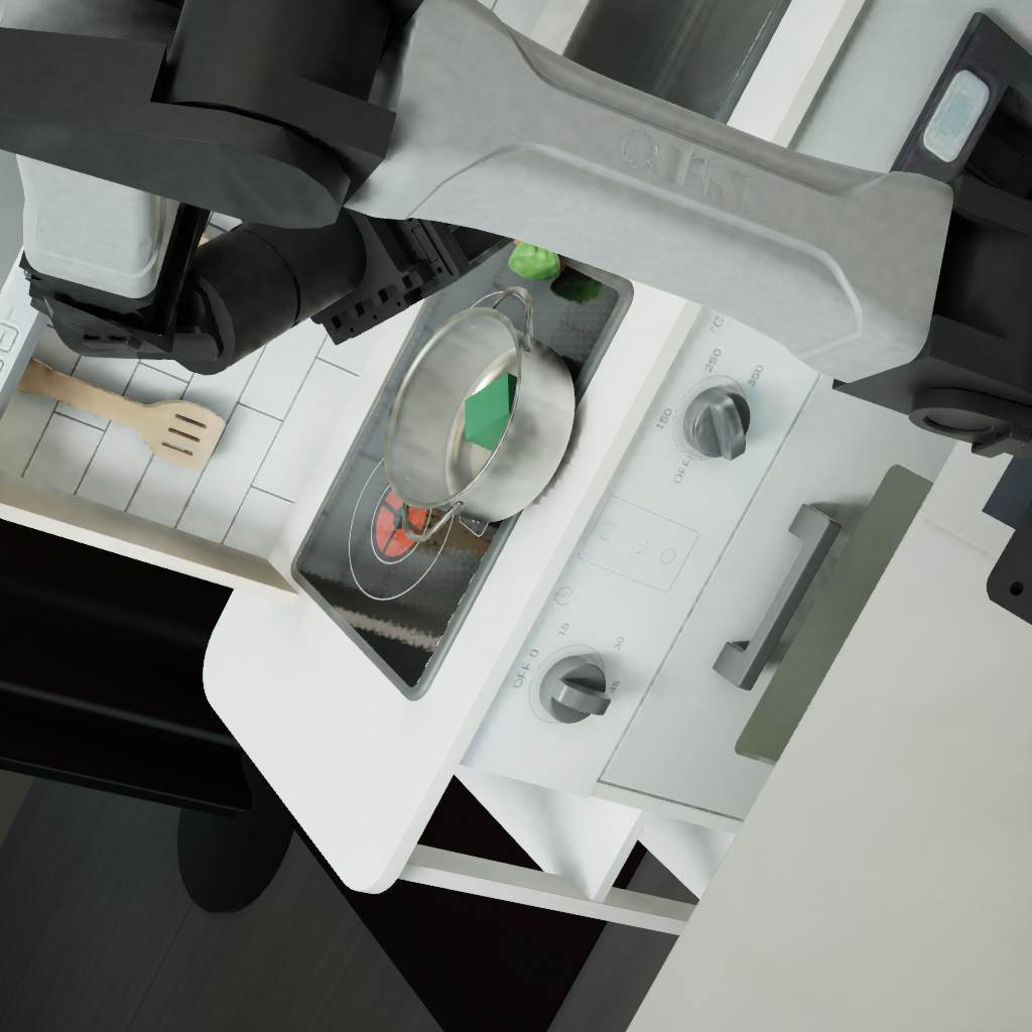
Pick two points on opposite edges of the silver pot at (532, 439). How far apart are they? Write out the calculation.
Real span ≈ 12.5 cm
Opposite edges: (385, 463), (569, 372)
Span in pixels = √((569 - 385)² + (463 - 372)²) = 205 px
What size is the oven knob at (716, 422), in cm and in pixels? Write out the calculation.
Real span ≈ 4.1 cm
Opposite edges: (711, 457), (722, 387)
Span in pixels = √((722 - 711)² + (457 - 387)²) = 71 px
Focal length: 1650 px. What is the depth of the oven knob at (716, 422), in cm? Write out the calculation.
Depth = focal length × real span / span in pixels = 1650 × 4.1 / 71 = 95.3 cm
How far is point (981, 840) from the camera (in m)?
0.812
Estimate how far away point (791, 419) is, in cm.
99.3
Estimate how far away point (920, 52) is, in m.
0.931
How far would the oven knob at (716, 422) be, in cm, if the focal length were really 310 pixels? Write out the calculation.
Depth = focal length × real span / span in pixels = 310 × 4.1 / 71 = 17.9 cm
